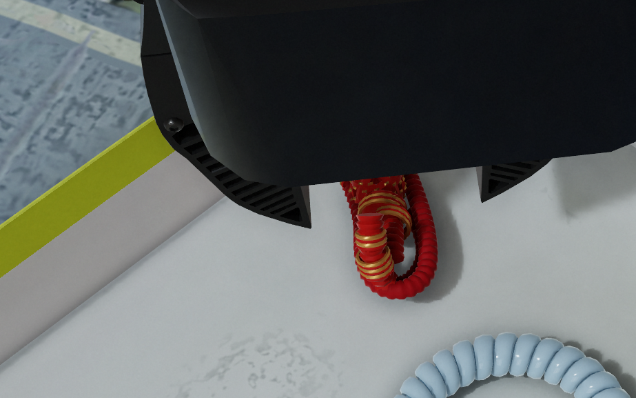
Q1. From the point at column 172, row 366, how far is the red braided bracelet near column 371, row 227?
a) 33mm b) 97mm c) 165mm d) 56mm
A1. d

Q2. Is the distance from the camera to the red braided bracelet near column 371, row 227 greater than the distance to the point at column 343, row 61?
a) Yes b) No
A2. a

Q3. How far are the blue spiral hair tie near column 504, row 354 and the point at column 369, row 222 from each other?
a) 41mm b) 27mm
A3. a

Q4. Depth of the blue spiral hair tie near column 504, row 354 from the viewer?
a) 350mm b) 90mm c) 141mm d) 222mm
A4. a

Q5. Depth to the point at column 493, row 224, please.
a) 814mm b) 382mm
A5. b

